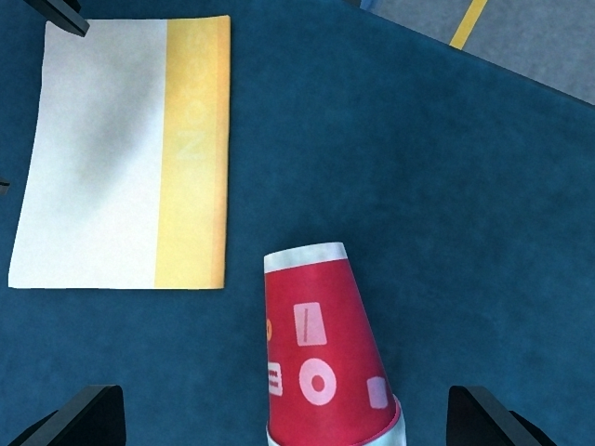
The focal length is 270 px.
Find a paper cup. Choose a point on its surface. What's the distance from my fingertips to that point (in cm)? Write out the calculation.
Where the fingertips would meet: at (286, 398), depth ≈ 7.7 cm
Paper cup: at (329, 361), depth ≈ 13.4 cm
Ahead = object depth - fingertip depth = 13.4 - 7.7 = 5.7 cm
Right of the fingertips ≈ 1.9 cm
Down from the fingertips ≈ 1.9 cm
Distance = √(ahead² + right² + down²) = √(5.7² + 1.9² + 1.9²) = 6.3 cm
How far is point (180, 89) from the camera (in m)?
0.21
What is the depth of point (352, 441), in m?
0.12
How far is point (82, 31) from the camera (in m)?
0.14
